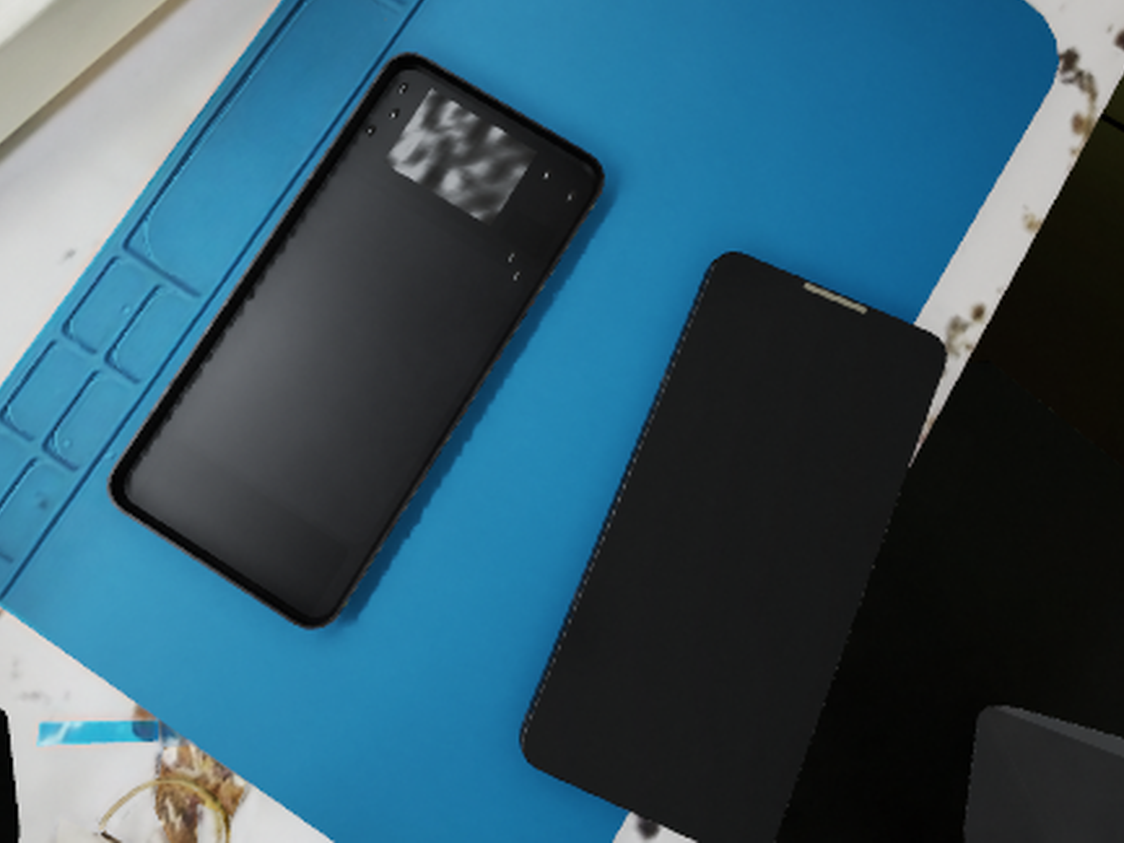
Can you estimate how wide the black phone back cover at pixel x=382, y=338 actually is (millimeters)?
73
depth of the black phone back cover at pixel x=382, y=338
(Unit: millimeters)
260
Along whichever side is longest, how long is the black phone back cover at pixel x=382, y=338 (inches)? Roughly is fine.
6
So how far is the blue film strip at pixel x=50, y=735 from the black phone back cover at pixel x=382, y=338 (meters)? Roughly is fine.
0.14
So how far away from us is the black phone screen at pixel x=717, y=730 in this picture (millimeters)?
239
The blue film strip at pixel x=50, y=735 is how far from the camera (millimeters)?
245
